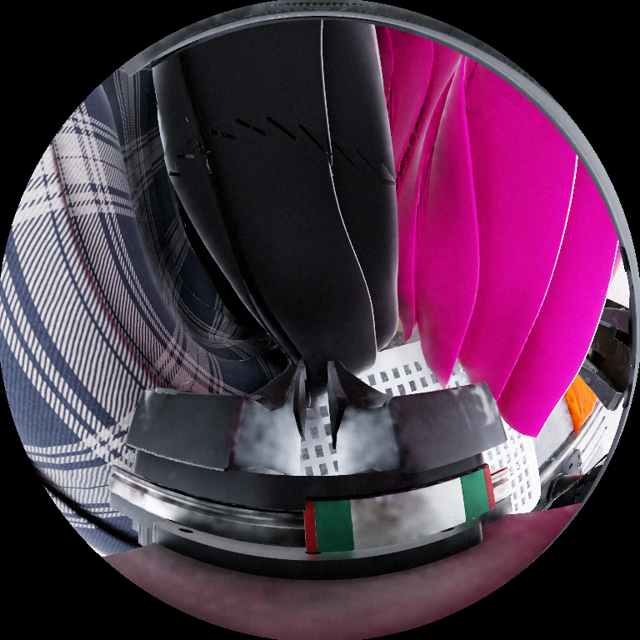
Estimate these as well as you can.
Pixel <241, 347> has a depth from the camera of 170 millimetres.
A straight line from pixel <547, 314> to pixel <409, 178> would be 105 millimetres long.
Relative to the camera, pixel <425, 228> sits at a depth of 100 millimetres.
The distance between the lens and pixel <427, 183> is 89 millimetres.
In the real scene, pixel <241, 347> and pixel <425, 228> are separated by 154 millimetres, point to point.
